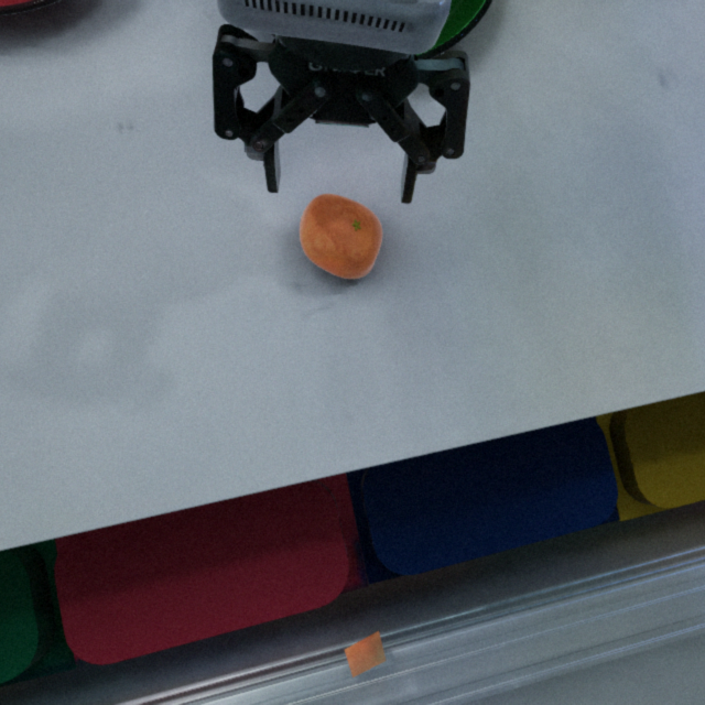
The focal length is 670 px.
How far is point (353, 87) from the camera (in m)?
0.379
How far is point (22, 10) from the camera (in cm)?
47.7
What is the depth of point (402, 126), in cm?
39.6
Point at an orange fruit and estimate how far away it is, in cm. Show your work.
Pixel: (349, 228)
Edges: (300, 220), (378, 251)
Span in the image = √((378 - 300)² + (251 - 220)²) = 84 px
Real span ≈ 6.0 cm
Depth = focal length · real span / span in the image = 670 · 6.0 / 84 = 47.9 cm
